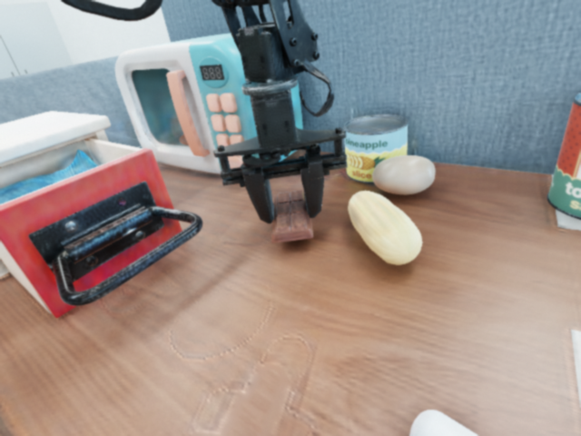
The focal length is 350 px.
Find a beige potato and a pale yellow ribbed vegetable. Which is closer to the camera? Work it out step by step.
Beige potato: pixel (419, 173), depth: about 30.8 cm
Pale yellow ribbed vegetable: pixel (387, 235), depth: about 22.9 cm
Comparison: 22.9 < 30.8
Answer: pale yellow ribbed vegetable
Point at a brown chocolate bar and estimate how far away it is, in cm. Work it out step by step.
Position in the image: (297, 223)
Opposite edges: (274, 218), (307, 214)
Size in the image = sqrt((307 - 274)^2 + (218 - 214)^2) = 33 px
Actual size: about 2.8 cm
Depth = focal length * actual size / size in the image = 350 * 2.8 / 33 = 29.7 cm
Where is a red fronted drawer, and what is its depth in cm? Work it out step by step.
Position in the image: (64, 224)
Opposite edges: (4, 264), (156, 162)
Size in the image = sqrt((156 - 4)^2 + (264 - 162)^2) = 183 px
Actual size: about 13.2 cm
Depth = focal length * actual size / size in the image = 350 * 13.2 / 183 = 25.2 cm
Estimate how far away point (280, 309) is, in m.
0.226
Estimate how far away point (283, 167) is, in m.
0.271
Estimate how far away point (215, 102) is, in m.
0.369
